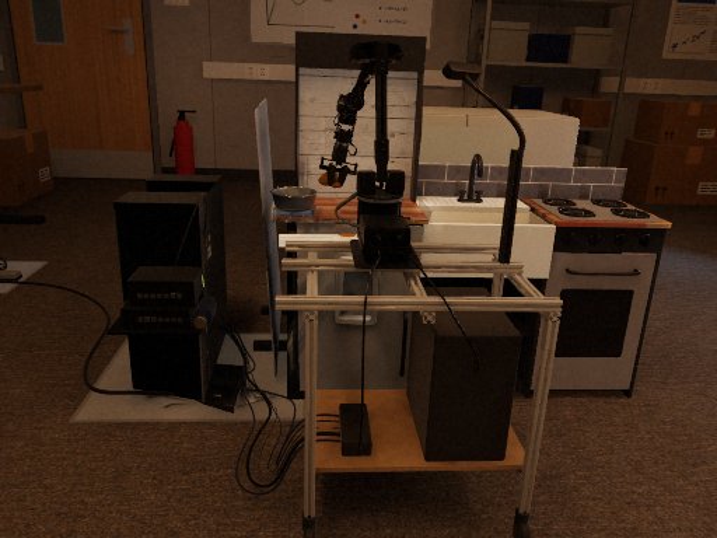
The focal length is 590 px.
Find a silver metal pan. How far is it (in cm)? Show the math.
Location: (287, 194)
Opposite edges: (273, 197), (316, 197)
Apparent size = 316 - 273 = 43 px
Physical size ≈ 10.5 cm
Depth = focal length × physical size / apparent size = 590 × 10.5 / 43 = 144.1 cm
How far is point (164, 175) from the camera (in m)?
1.86
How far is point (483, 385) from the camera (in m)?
1.08
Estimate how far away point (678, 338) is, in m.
2.13
